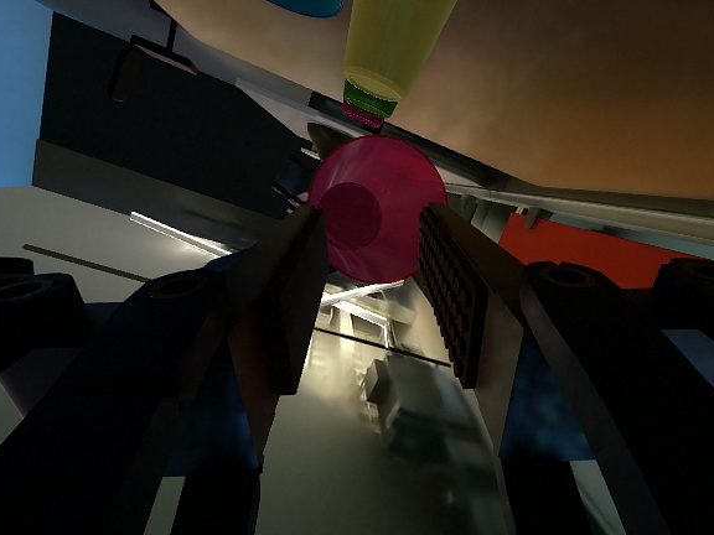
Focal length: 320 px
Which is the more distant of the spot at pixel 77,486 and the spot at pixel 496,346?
spot at pixel 496,346

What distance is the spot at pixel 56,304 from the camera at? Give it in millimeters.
40

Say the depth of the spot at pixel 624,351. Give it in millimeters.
25

